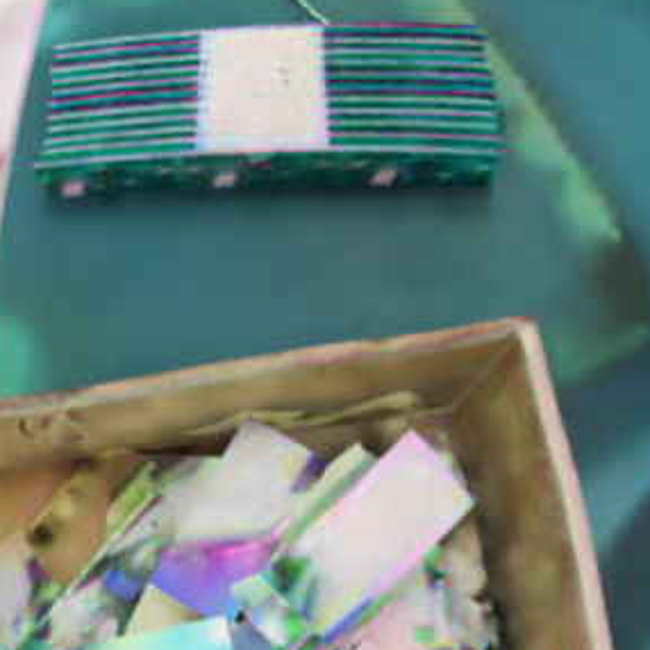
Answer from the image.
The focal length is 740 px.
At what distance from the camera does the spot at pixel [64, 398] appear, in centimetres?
About 17 centimetres
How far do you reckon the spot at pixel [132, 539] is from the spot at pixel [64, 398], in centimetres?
About 5 centimetres
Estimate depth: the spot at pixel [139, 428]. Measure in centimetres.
About 21 centimetres
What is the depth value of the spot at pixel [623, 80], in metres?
About 0.30 metres
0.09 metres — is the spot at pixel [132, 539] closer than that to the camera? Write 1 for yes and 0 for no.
0
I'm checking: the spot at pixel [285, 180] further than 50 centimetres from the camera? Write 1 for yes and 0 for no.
0
